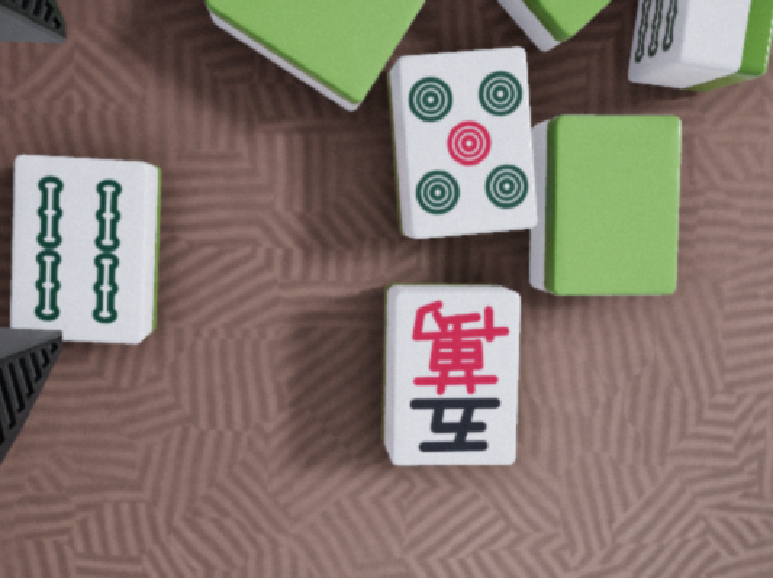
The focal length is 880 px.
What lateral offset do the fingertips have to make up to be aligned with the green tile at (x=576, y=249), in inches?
Right 5.4in
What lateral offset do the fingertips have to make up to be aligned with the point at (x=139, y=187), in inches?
Right 0.7in
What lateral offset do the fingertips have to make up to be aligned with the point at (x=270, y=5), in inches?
Right 2.1in
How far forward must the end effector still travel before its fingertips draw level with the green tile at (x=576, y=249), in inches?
2.0in
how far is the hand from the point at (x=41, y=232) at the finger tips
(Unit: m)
0.034m
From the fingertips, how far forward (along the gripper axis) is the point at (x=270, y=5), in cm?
3.9cm
